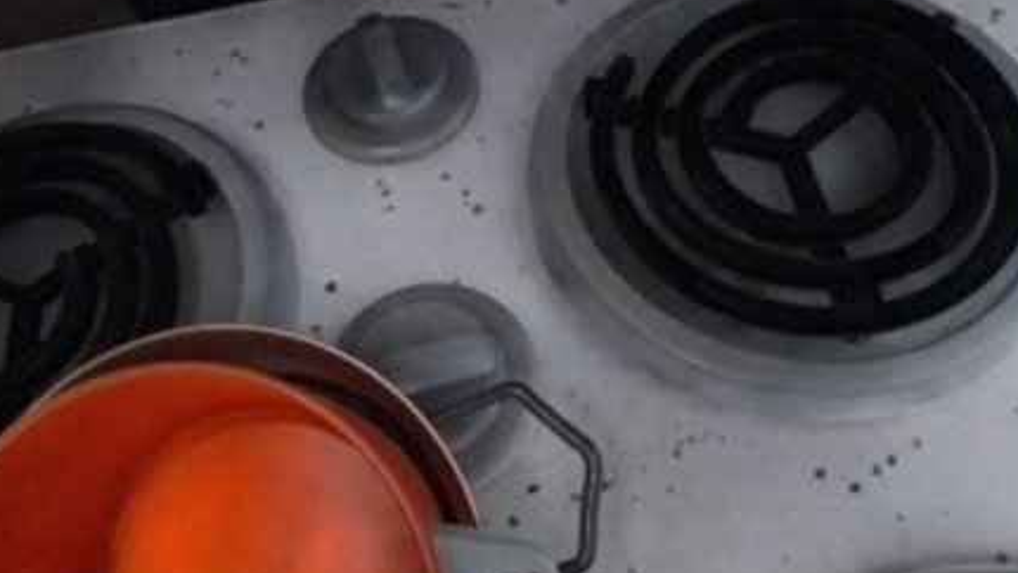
I'd like to know the width of the stove knob at pixel (410, 79). I need it in centimetres. Answer: about 3.7 cm
Estimate the distance between the camera and the stove knob at pixel (410, 79). I need it in centimetres. Answer: about 18.1 cm
